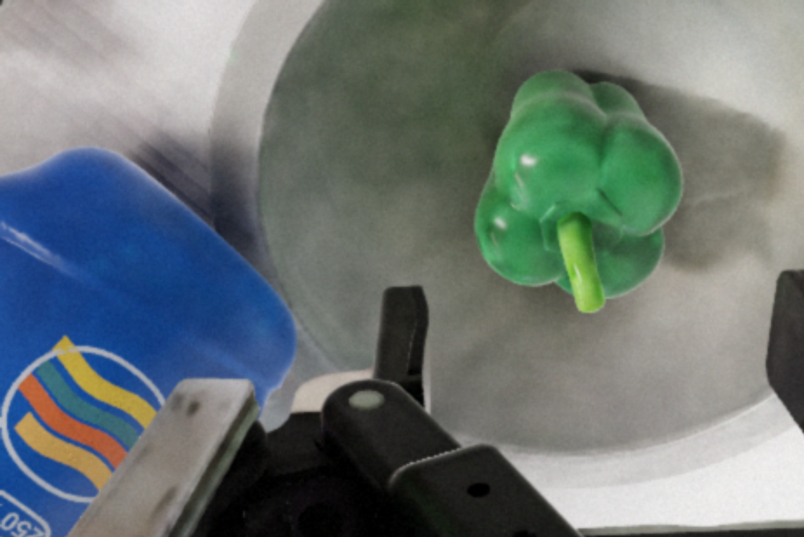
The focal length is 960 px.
the green pepper physical width (centimeters): 4.2
the green pepper camera distance (centimeters): 21.2
